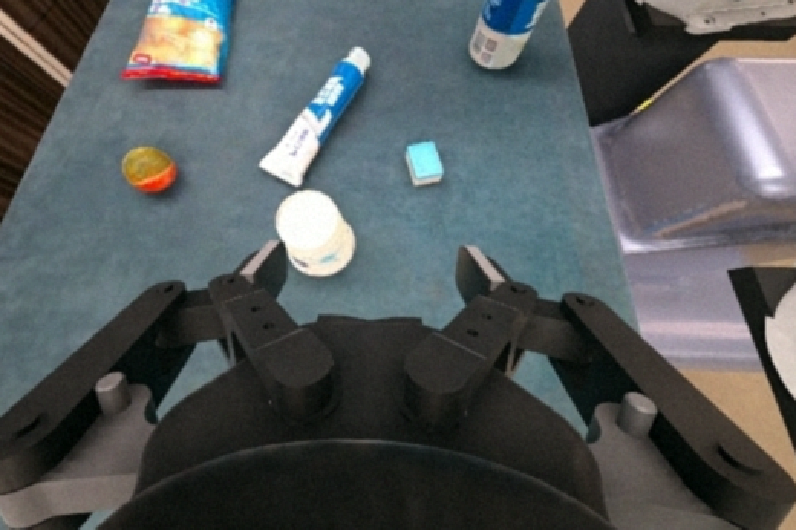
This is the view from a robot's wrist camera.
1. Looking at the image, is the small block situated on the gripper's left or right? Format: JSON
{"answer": "right"}
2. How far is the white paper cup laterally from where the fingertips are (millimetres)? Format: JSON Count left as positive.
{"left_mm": 46}
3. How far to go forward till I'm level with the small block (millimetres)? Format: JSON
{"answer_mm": 199}
